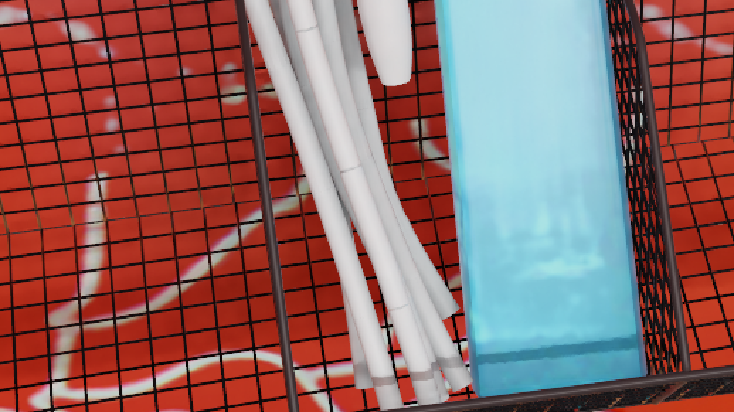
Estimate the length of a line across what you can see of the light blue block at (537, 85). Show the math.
True size: about 5.1 cm
Endpoints: (443, 103), (613, 71)
Size in the image = sqrt((613 - 443)^2 + (103 - 71)^2) = 173 px
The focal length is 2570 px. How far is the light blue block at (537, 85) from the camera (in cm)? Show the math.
Distance = focal length * true size / size in the image = 2570 * 5.1 / 173 = 75.8 cm
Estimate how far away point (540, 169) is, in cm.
75.5
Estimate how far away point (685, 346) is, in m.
0.715
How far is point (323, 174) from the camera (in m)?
0.744
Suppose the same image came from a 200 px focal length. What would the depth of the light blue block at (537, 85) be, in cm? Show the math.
Distance = focal length * true size / size in the image = 200 * 5.1 / 173 = 5.9 cm
